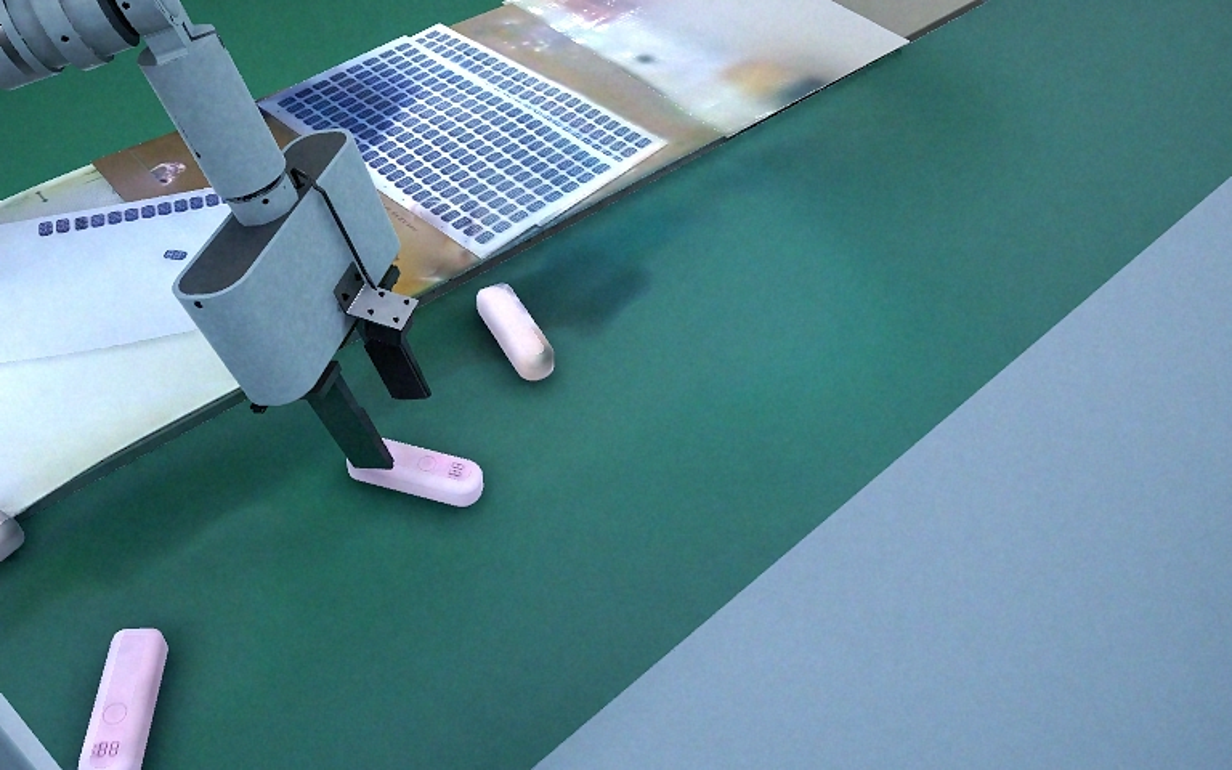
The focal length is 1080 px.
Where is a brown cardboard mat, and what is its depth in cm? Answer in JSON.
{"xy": [567, 61], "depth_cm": 113.3}
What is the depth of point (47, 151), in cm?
217.0
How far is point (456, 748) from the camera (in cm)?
64.3
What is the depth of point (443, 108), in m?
1.06
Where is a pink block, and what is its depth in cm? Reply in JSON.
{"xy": [520, 352], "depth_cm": 83.1}
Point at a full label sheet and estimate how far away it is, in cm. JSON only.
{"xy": [445, 132], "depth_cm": 103.1}
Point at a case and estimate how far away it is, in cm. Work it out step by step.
Pixel: (143, 663)
Endpoints: (98, 694), (153, 708)
Span in pixels = sqrt((153 - 98)^2 + (708 - 694)^2) = 57 px
Real span: about 3.2 cm
Depth = focal length * real span / span in pixels = 1080 * 3.2 / 57 = 60.6 cm
